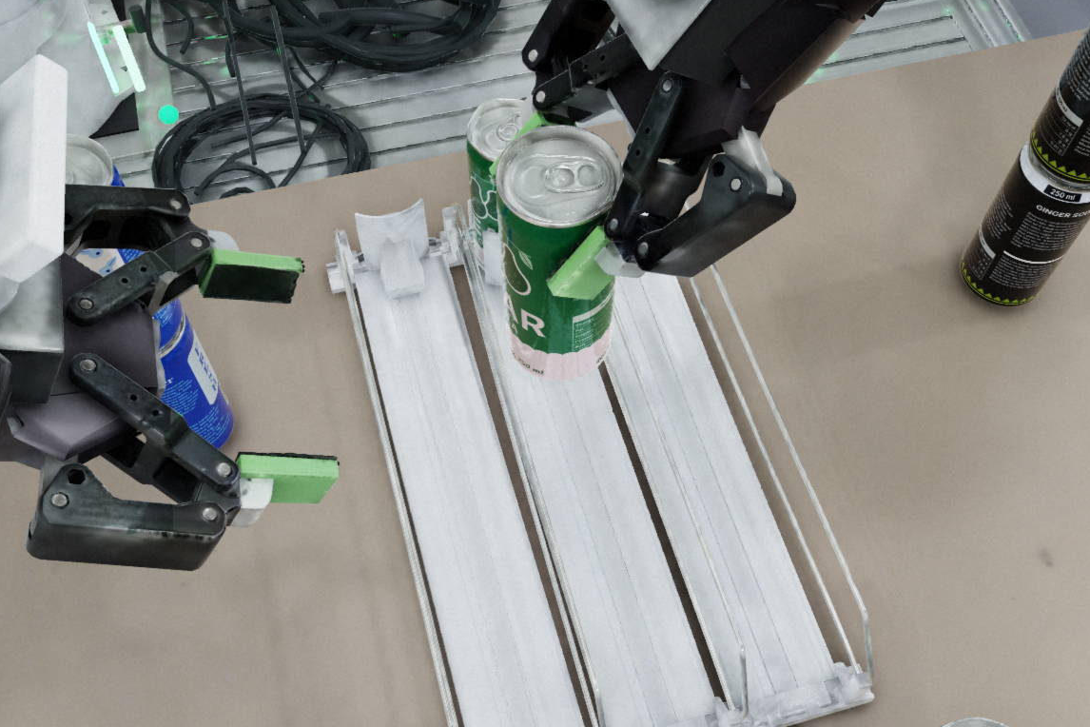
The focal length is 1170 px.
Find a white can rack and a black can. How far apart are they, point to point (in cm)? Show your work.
White can rack: at (656, 371), depth ≈ 77.9 cm
Black can: at (1041, 229), depth ≈ 73.2 cm
Difference across the image ≈ 25.2 cm
Depth difference = 77.9 - 73.2 = 4.7 cm
Straight-line distance = √(difference across the image² + depth difference²) = √(25.2² + 4.7²) = 25.6 cm
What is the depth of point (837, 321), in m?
0.810
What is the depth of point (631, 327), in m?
0.796
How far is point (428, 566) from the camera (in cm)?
71.1
